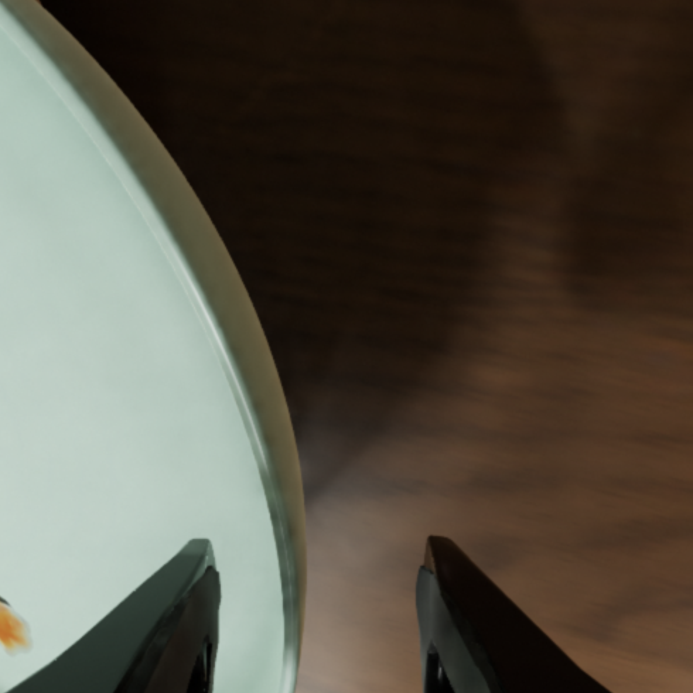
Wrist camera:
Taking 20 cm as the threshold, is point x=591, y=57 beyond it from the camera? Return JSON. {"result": false}
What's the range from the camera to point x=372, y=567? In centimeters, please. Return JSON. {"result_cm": 15.6}
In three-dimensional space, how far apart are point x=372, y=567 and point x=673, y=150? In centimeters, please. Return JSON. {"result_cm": 10.5}
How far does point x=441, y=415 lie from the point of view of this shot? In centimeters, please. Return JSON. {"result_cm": 13.6}
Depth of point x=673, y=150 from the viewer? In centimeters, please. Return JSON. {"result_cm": 10.8}
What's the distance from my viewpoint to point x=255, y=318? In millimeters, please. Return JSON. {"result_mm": 85}
